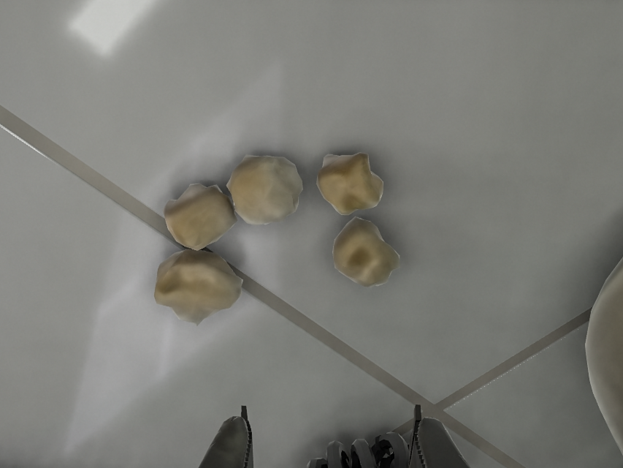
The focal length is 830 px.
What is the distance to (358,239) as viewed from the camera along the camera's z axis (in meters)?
0.16

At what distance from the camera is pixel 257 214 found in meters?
0.15

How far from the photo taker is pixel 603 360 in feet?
0.53

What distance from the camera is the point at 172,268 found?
0.534 feet

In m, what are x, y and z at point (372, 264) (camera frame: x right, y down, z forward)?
(0.012, 0.006, 0.161)

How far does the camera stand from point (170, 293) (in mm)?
164

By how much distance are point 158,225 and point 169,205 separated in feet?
0.04

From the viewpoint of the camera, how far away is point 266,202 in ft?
0.49

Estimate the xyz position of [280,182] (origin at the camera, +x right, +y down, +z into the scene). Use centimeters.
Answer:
(-0.6, -0.9, 14.9)

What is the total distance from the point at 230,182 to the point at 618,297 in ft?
0.25

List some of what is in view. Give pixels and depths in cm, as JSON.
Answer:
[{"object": "loose crown", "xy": [367, 251], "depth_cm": 15.9}]

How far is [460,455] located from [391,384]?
3.02 inches

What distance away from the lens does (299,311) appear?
0.18 m

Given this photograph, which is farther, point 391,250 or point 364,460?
point 364,460

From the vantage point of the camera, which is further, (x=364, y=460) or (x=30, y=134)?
(x=364, y=460)

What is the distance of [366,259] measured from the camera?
0.526ft
